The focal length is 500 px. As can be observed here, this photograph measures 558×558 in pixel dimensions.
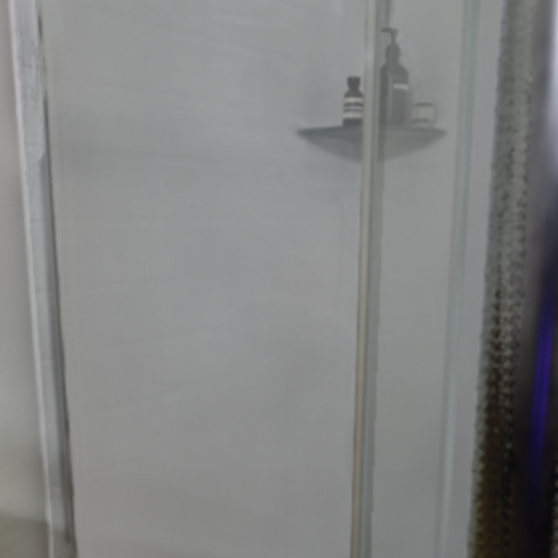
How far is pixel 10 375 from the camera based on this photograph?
841 mm

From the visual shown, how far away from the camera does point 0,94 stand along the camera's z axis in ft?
2.575

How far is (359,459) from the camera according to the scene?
18.3cm

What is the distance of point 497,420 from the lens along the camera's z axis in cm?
7.6

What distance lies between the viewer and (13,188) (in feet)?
2.659

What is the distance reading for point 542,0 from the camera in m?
0.065

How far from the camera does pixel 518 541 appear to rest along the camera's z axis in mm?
76
